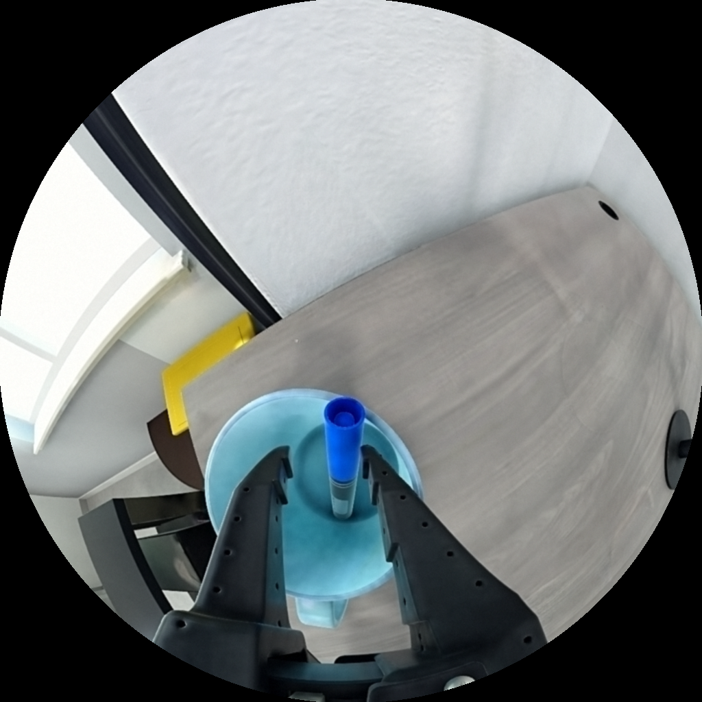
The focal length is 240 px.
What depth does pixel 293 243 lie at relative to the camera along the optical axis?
0.640ft

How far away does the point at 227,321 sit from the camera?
54.1 centimetres

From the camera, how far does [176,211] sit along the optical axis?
20.8 cm

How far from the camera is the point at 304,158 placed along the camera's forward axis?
0.430 ft

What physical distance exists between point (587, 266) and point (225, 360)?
1.575 ft

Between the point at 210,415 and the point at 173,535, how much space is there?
0.616 meters

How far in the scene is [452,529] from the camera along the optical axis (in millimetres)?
149

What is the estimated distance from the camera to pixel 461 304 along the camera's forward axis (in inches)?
8.54

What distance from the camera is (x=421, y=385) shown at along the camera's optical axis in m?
0.197

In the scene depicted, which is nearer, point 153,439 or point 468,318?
point 468,318

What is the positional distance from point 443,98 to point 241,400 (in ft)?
1.090

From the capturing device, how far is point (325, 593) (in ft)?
0.207

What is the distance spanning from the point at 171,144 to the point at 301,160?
0.090m

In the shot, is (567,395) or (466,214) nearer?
(567,395)

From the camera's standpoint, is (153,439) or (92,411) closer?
(92,411)

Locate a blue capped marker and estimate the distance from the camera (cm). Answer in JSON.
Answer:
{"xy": [339, 502], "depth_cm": 12.4}

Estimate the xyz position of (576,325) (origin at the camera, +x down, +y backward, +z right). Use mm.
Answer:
(-28, -186, 251)

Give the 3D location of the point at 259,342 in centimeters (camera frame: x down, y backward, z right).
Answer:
(-0.9, -23.8, -9.4)
